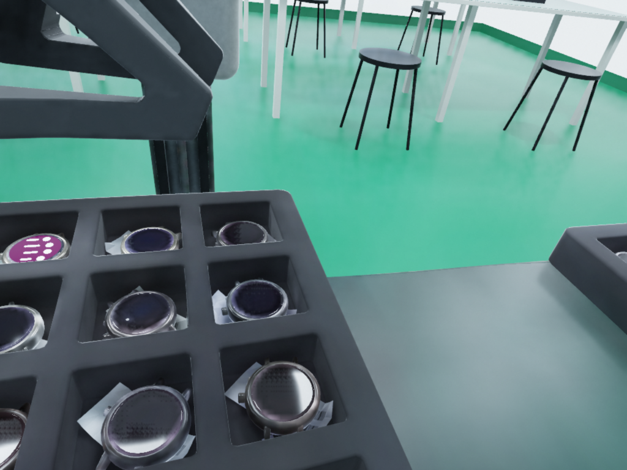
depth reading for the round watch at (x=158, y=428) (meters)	0.195
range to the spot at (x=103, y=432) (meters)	0.191
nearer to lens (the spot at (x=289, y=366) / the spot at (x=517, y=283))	spot at (x=289, y=366)
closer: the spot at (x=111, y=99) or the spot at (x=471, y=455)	spot at (x=111, y=99)
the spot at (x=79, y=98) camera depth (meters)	0.097
